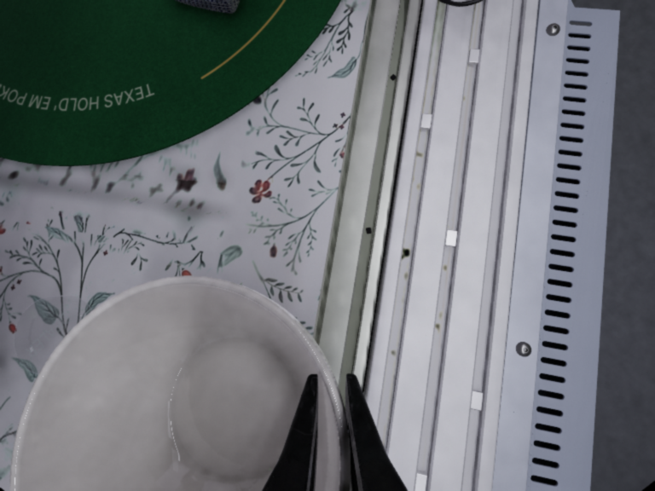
Between the surface at (67, 7) and the surface at (471, 450), the greater distance from the camera belongs to the surface at (67, 7).
From where the picture was taken, the surface at (140, 425) is about 143 millimeters away.
The surface at (243, 100) sits 244 millimeters from the camera.
